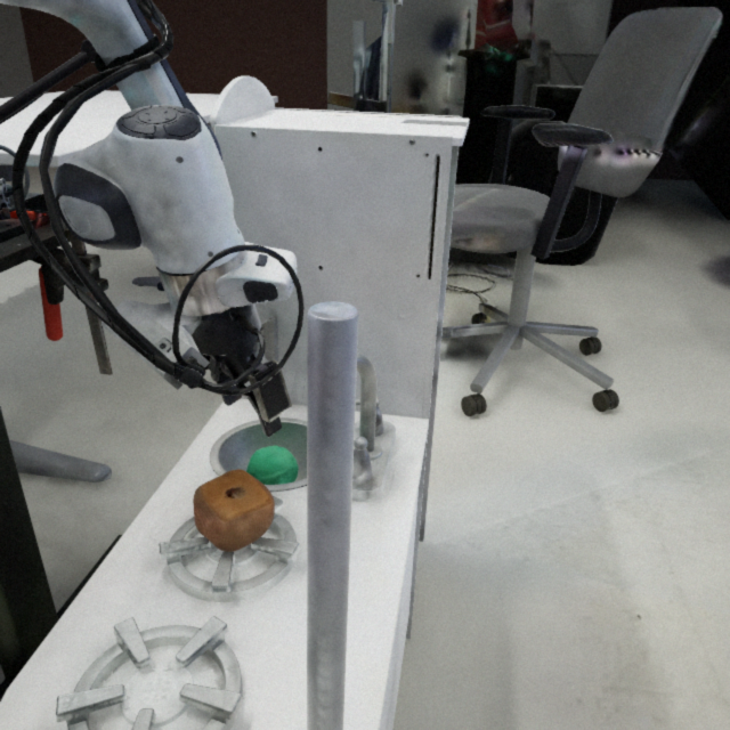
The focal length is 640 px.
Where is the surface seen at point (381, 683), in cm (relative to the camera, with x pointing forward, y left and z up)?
(53.3, -1.4, -26.4)

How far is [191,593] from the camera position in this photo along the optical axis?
2.002 ft

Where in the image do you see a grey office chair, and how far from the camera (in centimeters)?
[640, 75], 172.4 centimeters

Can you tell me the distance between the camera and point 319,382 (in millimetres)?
321

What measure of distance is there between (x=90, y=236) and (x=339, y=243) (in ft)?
1.039

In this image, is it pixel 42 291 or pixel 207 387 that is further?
pixel 42 291

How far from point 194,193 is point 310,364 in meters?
0.296

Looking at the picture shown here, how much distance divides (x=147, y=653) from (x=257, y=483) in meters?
0.180

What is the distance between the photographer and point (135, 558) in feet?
2.147

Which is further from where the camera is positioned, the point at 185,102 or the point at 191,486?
the point at 191,486

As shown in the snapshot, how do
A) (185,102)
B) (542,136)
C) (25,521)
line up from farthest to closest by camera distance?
(542,136) → (25,521) → (185,102)

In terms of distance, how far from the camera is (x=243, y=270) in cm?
61.0

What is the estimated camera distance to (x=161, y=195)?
1.785 ft

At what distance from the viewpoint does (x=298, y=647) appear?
0.563m

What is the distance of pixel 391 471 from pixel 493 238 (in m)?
1.026

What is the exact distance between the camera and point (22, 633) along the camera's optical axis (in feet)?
3.058

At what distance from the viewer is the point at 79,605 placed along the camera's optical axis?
0.599 meters

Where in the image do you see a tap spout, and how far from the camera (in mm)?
(368, 430), 782 mm

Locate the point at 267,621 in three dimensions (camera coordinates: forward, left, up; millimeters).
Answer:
(587, 89, -234)
